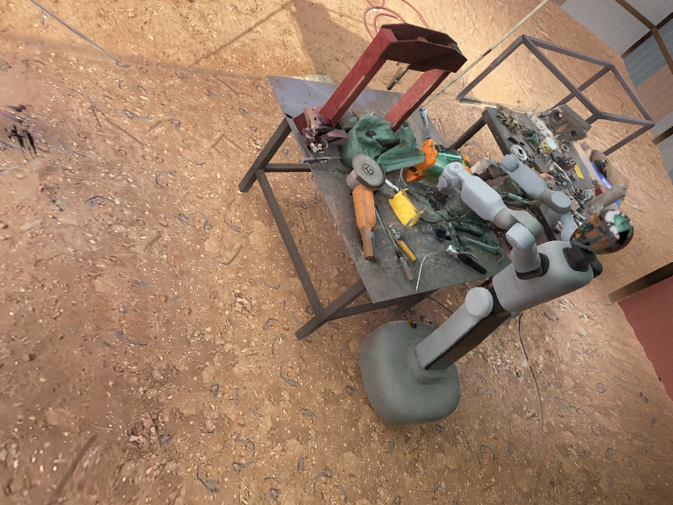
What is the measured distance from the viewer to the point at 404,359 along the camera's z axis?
9.498ft

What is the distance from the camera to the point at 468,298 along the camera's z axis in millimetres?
2556

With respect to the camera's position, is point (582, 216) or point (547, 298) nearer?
point (547, 298)

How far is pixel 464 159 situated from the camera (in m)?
2.77

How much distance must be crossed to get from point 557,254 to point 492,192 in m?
0.48

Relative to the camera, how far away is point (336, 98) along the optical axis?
7.772 feet

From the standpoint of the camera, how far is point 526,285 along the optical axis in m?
2.32

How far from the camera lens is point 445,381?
2.98m

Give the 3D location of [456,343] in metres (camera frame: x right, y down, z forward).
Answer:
(0.591, 0.445, 2.672)

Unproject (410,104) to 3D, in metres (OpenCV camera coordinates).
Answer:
(0.354, -0.705, 2.601)

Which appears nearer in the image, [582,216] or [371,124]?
[371,124]

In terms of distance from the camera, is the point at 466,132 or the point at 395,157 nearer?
the point at 395,157

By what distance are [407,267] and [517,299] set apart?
0.50m

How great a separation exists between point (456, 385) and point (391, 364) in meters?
0.45

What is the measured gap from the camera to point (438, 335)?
2.74m

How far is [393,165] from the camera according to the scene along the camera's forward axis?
2.68m

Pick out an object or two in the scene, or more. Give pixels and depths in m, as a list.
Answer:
- yellow welding eyewear [409, 205]: 2.553 m
- orange angle grinder [368, 186]: 2.395 m

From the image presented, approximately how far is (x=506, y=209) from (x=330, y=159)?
0.90 metres
